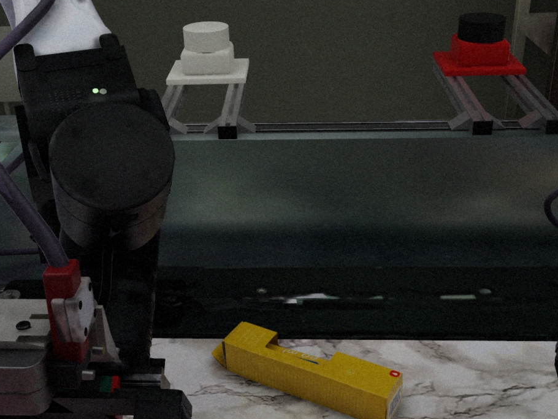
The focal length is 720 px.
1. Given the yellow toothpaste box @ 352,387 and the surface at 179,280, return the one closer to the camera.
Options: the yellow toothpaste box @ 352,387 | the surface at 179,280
the yellow toothpaste box @ 352,387
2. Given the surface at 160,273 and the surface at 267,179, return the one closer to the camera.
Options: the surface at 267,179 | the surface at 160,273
the surface at 160,273
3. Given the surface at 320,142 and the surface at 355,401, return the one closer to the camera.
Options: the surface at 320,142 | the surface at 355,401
the surface at 355,401
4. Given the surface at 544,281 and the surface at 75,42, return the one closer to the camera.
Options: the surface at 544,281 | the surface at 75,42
the surface at 75,42
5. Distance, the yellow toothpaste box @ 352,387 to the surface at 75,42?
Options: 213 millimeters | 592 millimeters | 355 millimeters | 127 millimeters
355 millimeters
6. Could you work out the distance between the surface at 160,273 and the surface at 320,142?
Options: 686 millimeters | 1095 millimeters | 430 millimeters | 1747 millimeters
430 millimeters
